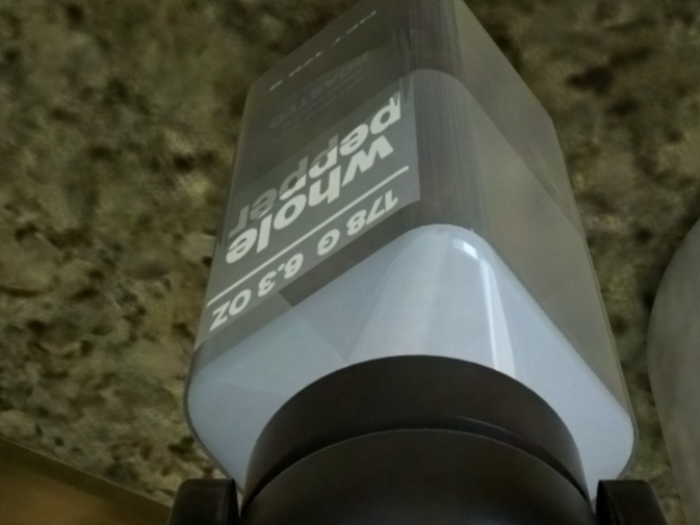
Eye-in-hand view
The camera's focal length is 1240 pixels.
<question>Please verify whether the lens is less than 30 centimetres from the point at (473,379).</question>
<answer>Yes.</answer>
<question>Please verify whether the lens is less than 10 centimetres from the point at (388,422).</question>
<answer>No.</answer>
<question>Please verify whether the lens is less than 17 centimetres from the point at (172,103).</question>
<answer>No.</answer>
<question>Please verify whether the lens is less than 13 centimetres from the point at (42,134).</question>
<answer>No.</answer>
<question>Please verify whether the lens is less than 8 centimetres from the point at (426,426).</question>
<answer>No.</answer>
<question>Please verify whether the lens is less than 11 centimetres from the point at (469,420).</question>
<answer>No.</answer>
